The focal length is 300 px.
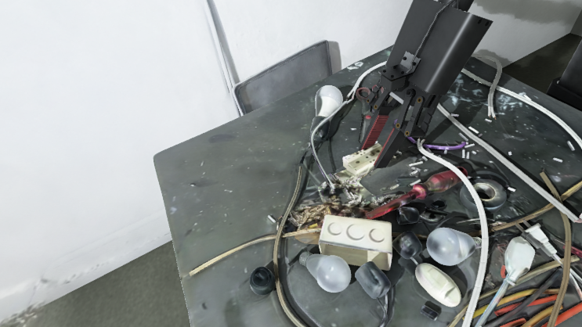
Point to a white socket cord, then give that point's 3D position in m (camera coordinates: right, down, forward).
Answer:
(518,260), at (0.313, 0.134, 0.405)

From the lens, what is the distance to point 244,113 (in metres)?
1.158

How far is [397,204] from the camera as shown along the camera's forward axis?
47.5 cm

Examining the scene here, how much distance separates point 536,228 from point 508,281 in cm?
9.8

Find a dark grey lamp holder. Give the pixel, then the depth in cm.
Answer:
(370,274), 40.9 cm

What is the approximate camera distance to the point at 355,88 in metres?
0.728

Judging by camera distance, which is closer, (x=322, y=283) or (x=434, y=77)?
(x=434, y=77)

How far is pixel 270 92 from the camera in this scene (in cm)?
116.4

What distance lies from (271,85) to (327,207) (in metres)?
0.738

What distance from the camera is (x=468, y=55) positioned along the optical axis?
35.4 cm

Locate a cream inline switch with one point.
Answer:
(435, 277)

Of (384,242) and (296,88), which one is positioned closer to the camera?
(384,242)

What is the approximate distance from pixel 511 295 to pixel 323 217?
0.919 feet

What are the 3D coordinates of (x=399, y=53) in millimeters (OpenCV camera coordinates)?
(148, -149, 405)

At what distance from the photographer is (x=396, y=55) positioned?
41.0 centimetres

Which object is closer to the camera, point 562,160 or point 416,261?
point 416,261

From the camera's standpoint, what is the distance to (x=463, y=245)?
15.96 inches

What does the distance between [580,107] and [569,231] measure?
362 millimetres

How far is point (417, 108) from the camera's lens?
0.389 m

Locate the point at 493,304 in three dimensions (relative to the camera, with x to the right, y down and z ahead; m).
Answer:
(0.259, 0.181, 0.377)

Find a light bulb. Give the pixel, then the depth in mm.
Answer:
(443,251), 407 mm
